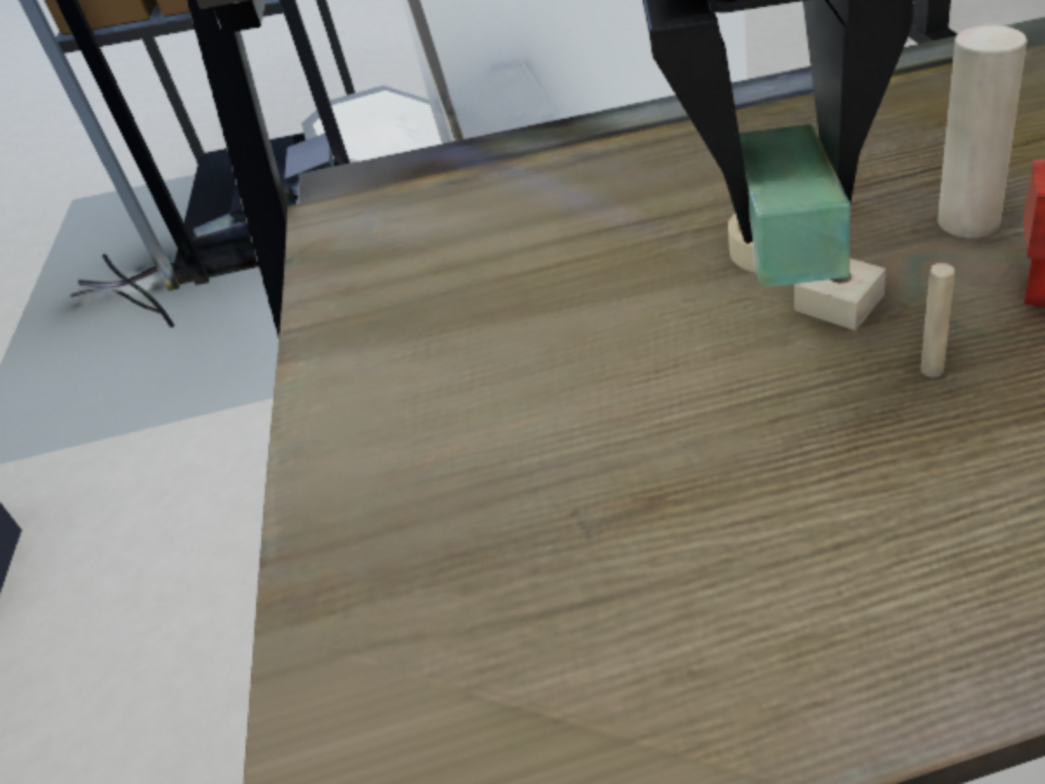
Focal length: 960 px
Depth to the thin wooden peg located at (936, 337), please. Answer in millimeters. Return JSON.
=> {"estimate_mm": 367}
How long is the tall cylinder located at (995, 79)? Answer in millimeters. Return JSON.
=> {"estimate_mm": 94}
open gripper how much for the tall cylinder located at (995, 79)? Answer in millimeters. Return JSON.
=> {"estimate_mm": 28}
